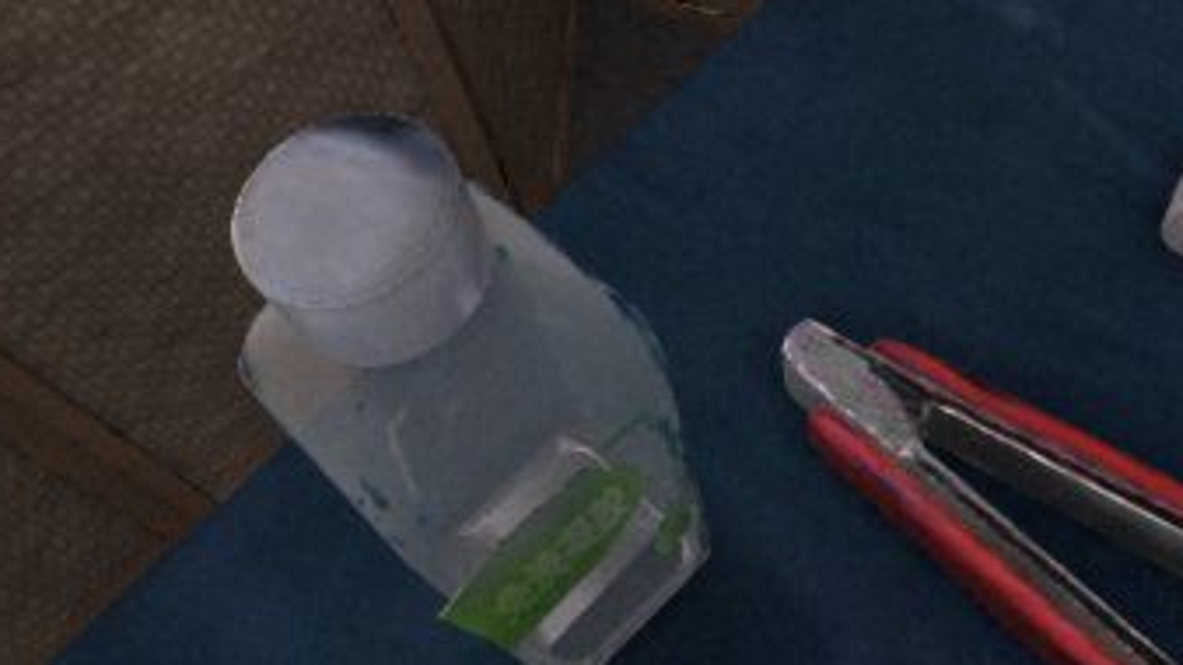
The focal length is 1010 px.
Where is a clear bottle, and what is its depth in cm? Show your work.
Position in the image: (575, 435)
Opposite edges: (378, 534), (639, 314)
Apparent size = √((639 − 378)² + (534 − 314)²) = 341 px
Physical size ≈ 5.3 cm
Distance = focal length × physical size / apparent size = 1010 × 5.3 / 341 = 15.7 cm
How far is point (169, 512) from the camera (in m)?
1.044
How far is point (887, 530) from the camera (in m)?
0.255
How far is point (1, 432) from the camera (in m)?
0.837
